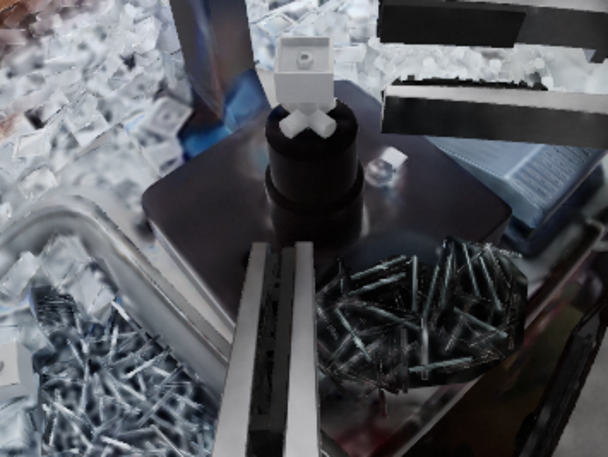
the spot at pixel [518, 308] or the spot at pixel [33, 291] in front: spot at pixel [518, 308]
the spot at pixel [122, 331] or the spot at pixel [353, 356] in front: spot at pixel [353, 356]
distance between the spot at pixel [33, 291] and the spot at pixel [353, 356] (mm): 148
lens-to-spot at pixel [143, 408] distance (mm): 218
the spot at pixel [338, 271] depth value (mm): 208
